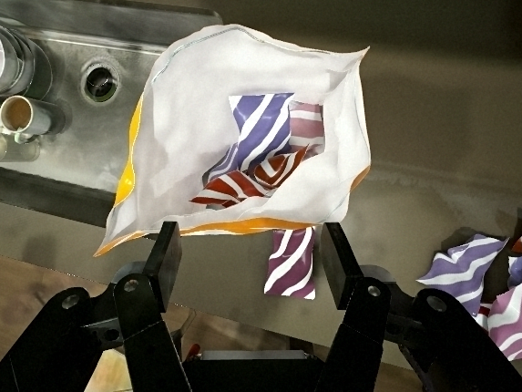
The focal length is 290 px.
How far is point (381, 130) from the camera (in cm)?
42.5
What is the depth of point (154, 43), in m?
0.674
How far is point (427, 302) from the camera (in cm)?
9.5
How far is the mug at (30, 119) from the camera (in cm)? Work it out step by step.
Physical size ~ 11.0 cm
Edges: (25, 143), (36, 100)
Size in pixels = sqrt((36 - 25)**2 + (143 - 100)**2) = 44 px
Distance = focal length * physical size / size in pixels = 290 * 11.0 / 44 = 72.5 cm
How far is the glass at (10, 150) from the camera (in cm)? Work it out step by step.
Physical size ~ 6.5 cm
Edges: (10, 134), (10, 162)
Size in pixels = 162 - 134 = 28 px
Distance = focal length * physical size / size in pixels = 290 * 6.5 / 28 = 67.3 cm
